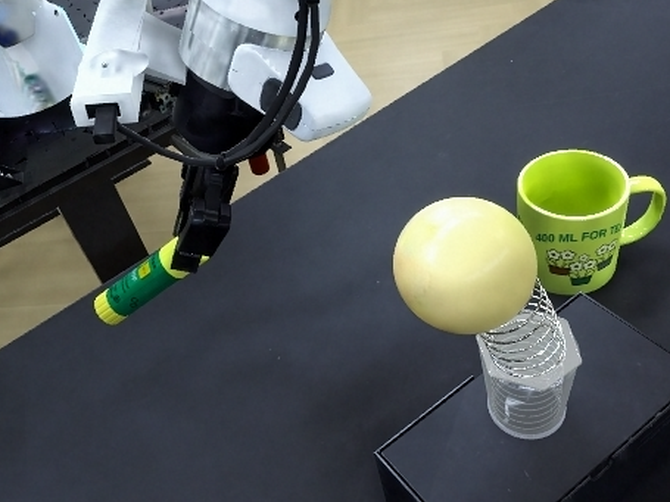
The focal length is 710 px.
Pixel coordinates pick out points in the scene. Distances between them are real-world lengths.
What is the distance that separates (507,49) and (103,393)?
640 mm

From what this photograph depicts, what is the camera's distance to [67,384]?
2.148ft

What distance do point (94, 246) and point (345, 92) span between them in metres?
0.666

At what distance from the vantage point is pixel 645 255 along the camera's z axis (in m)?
0.653

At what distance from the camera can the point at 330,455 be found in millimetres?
566

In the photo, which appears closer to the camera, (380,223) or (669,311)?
(669,311)

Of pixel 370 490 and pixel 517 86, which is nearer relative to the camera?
pixel 370 490

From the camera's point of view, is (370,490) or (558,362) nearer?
(558,362)

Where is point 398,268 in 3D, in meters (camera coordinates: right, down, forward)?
(0.033, 0.009, 0.374)

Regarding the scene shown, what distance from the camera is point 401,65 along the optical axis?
7.397ft

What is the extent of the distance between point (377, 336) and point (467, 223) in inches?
11.73

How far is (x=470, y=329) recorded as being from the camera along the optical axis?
0.366 m

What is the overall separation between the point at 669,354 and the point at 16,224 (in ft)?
2.288

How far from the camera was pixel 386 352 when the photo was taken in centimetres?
62.4

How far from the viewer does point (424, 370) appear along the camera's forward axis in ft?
1.988

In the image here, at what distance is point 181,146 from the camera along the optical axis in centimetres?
42.8

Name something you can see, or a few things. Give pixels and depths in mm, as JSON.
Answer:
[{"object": "mug", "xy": [573, 240], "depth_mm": 584}, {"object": "black box", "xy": [488, 498], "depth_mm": 447}, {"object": "toy", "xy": [446, 245], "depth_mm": 352}]

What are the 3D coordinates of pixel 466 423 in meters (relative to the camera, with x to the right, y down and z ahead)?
(0.087, 0.115, 0.483)
